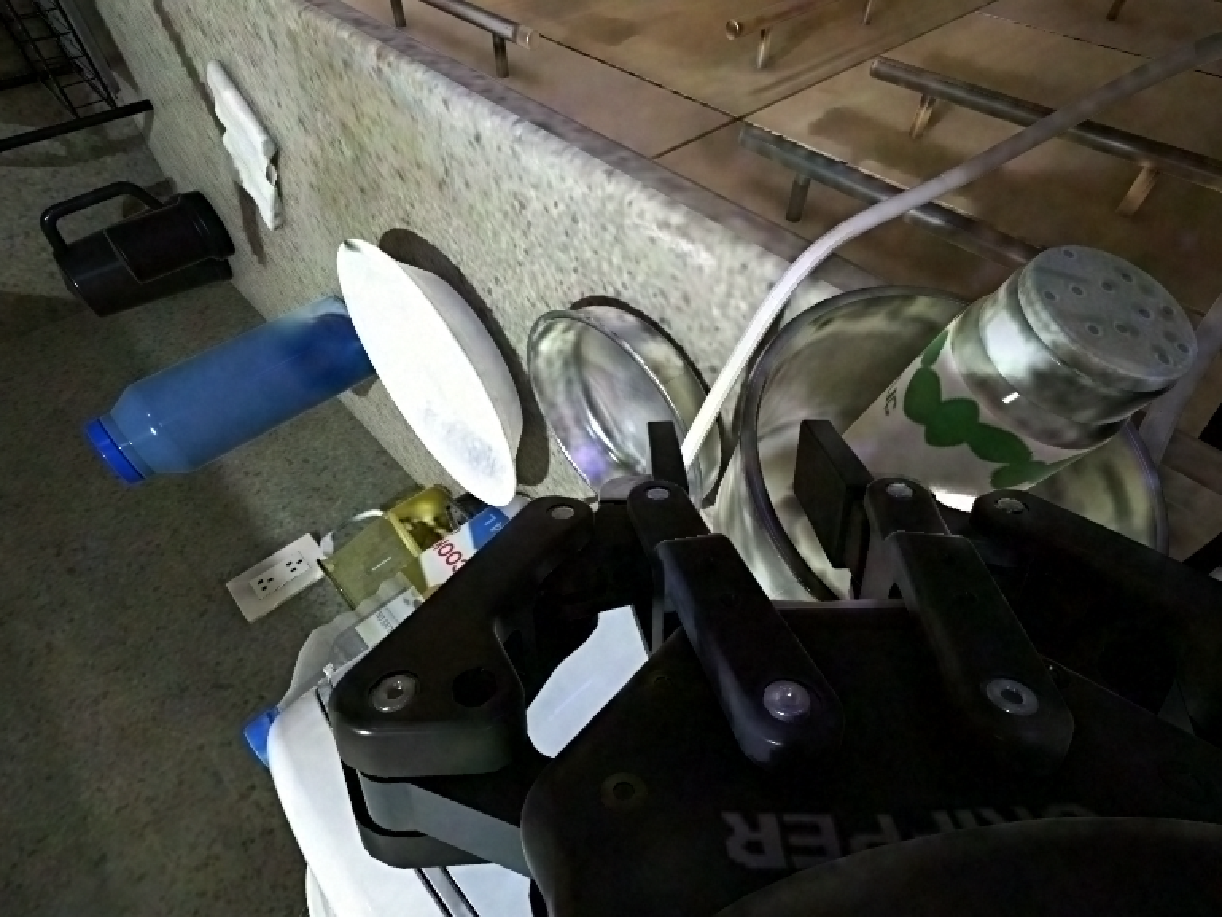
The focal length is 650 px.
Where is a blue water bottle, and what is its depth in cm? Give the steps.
Pixel: (179, 419)
Edges: (215, 345), (257, 437)
Span in the image = sqrt((257 - 215)^2 + (437 - 345)^2) = 101 px
Actual span ≈ 10.0 cm
Depth = focal length * actual span / span in the image = 650 * 10.0 / 101 = 64.4 cm
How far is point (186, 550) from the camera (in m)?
0.86
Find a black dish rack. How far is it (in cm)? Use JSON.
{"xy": [85, 53], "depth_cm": 82.3}
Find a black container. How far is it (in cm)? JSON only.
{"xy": [174, 226], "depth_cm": 94.1}
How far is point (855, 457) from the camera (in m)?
0.14
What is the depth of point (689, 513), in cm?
11.7
